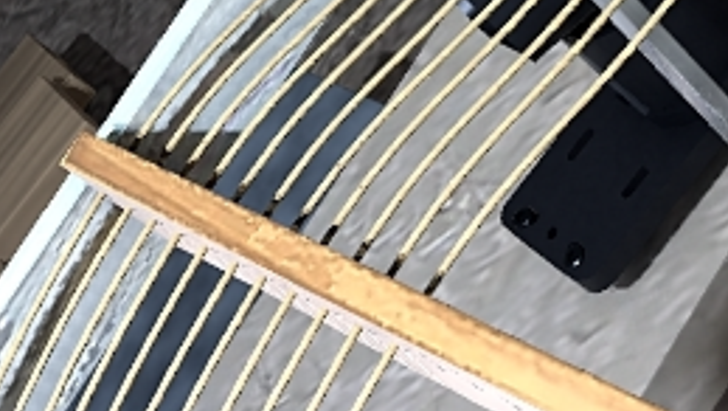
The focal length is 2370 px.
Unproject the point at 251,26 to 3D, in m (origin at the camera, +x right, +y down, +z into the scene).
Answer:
(-0.024, -0.039, 0.515)

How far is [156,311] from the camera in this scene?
5.750ft

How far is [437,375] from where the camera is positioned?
43.4cm

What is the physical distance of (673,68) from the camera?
0.59 meters

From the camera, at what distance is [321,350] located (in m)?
1.03

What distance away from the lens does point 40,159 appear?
2079 mm

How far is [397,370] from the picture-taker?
39.20 inches

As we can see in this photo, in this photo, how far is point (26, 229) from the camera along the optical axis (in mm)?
2076

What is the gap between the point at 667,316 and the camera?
0.91 metres

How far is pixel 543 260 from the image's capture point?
0.97 meters

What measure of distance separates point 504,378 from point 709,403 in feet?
1.79

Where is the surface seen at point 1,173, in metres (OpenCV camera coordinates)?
(-0.322, -0.029, 2.111)

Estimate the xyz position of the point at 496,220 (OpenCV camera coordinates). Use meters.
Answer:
(0.056, 0.007, 1.001)
